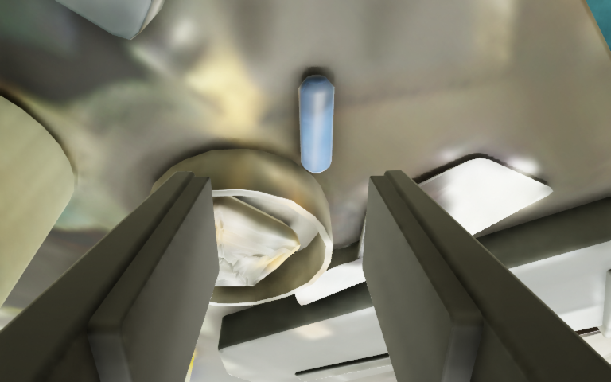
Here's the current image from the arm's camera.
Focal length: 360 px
What distance separates the spot at pixel (547, 348) from the spot at pixel (176, 106), in inches? Answer in JSON.

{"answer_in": 5.1}

the spot at pixel (176, 106) vs the spot at pixel (241, 380), which is further away
Answer in JSON.

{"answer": "spot at pixel (241, 380)"}

Which is farther away in this picture, the spot at pixel (30, 108) or the spot at pixel (275, 331)? Answer in JSON.

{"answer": "spot at pixel (275, 331)"}

Along the viewing direction, how far away is the spot at pixel (432, 44), in inches? Answer in JSON.

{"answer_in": 4.7}

What's the camera depth reading for the spot at pixel (577, 165), in inches? Answer in JSON.

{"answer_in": 6.2}

How far apart are the spot at pixel (432, 44) and the spot at pixel (241, 380) in real space, point to point, in inches? Answer in JSON.

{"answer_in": 11.9}

Can you tell how far the spot at pixel (547, 348) is from the camera, in inches? Answer in JSON.

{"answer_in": 1.2}

